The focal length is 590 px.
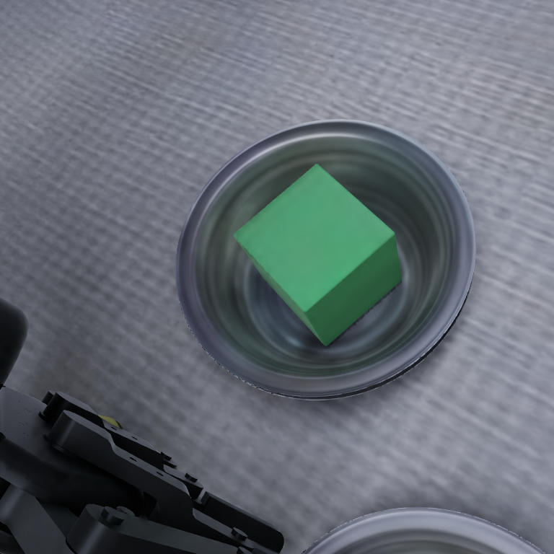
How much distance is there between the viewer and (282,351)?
280mm

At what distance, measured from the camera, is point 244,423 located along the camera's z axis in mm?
289

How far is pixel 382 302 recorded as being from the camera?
28.6 cm

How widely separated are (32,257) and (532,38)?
0.32 metres

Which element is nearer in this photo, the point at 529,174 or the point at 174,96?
the point at 529,174

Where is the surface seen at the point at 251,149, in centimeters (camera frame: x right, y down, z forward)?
(-1.3, -6.2, 28.7)

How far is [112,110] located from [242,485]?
0.846 feet

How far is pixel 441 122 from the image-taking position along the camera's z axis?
1.068ft

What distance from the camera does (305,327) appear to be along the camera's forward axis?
0.956ft

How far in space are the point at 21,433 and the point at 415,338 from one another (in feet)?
0.48

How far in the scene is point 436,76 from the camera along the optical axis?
338 millimetres

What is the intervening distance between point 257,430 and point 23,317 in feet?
0.49

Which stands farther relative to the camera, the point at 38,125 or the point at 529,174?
the point at 38,125

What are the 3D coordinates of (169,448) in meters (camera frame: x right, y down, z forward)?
(-0.054, 0.086, 0.294)

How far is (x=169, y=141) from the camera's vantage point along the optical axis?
0.37 m

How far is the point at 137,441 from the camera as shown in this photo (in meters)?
0.20

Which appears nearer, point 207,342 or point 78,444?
point 78,444
